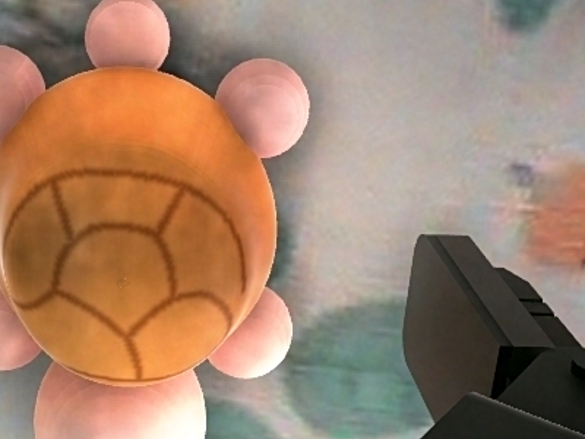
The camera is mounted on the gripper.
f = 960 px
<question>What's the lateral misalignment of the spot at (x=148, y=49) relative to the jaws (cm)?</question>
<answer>Right by 0.2 centimetres.</answer>
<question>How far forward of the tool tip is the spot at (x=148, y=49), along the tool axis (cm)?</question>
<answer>0.7 centimetres.</answer>
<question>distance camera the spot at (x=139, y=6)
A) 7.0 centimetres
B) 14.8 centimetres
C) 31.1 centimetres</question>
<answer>B)</answer>
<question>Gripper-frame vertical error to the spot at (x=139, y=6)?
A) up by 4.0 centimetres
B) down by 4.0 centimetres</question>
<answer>A)</answer>
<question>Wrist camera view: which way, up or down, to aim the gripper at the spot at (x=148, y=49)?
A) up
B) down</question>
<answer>A)</answer>
